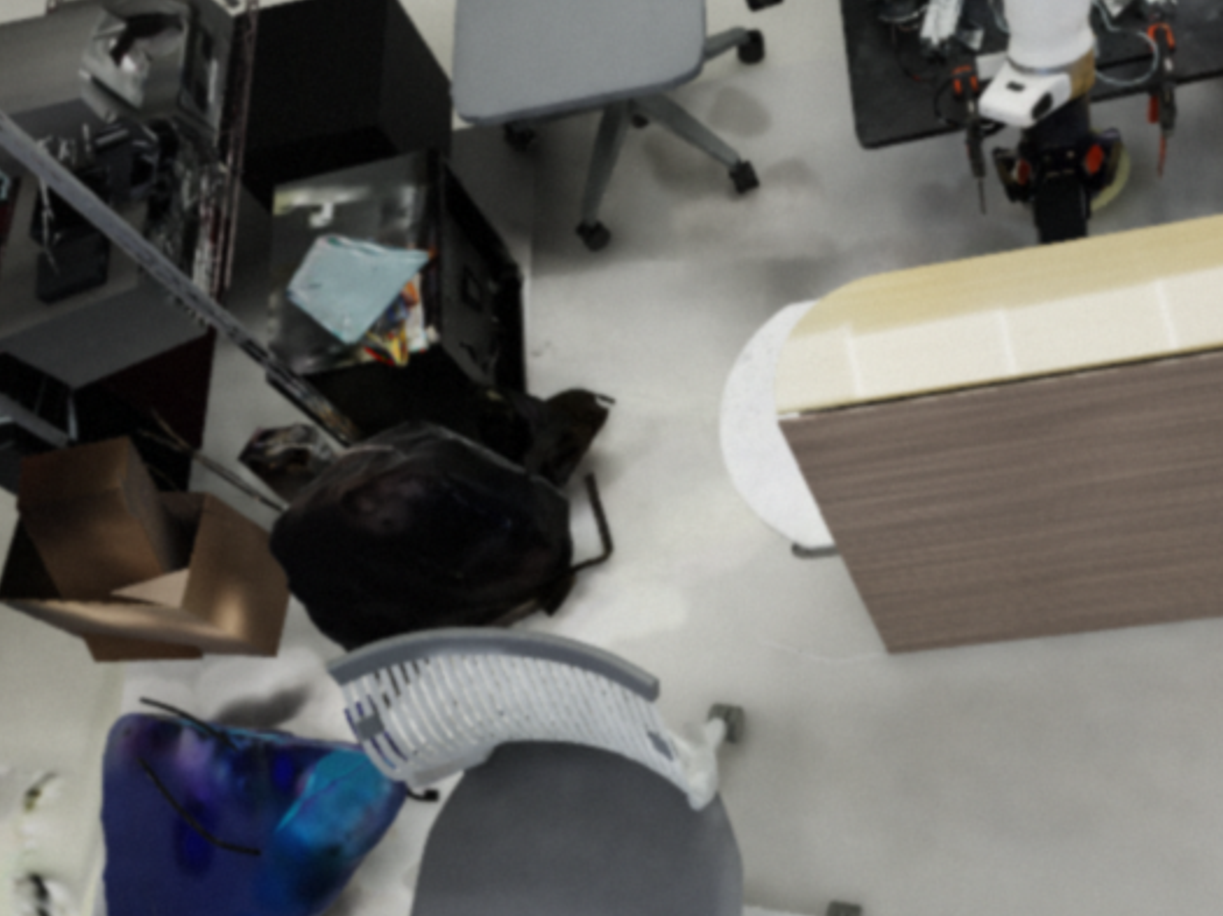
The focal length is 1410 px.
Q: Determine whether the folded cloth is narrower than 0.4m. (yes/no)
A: Yes.
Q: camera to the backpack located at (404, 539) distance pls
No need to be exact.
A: 2.4m.
